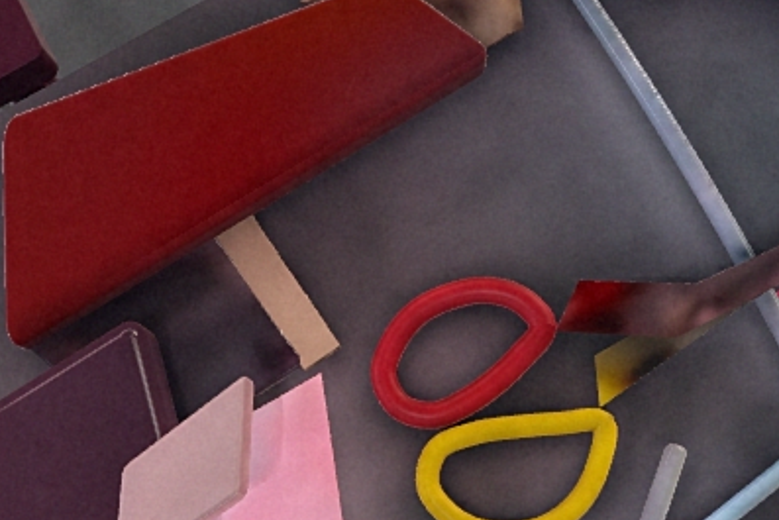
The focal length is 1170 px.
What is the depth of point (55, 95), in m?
0.50
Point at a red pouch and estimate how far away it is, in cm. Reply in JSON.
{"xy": [155, 173], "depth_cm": 45.8}
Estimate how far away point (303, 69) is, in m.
0.46
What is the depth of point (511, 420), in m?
0.44
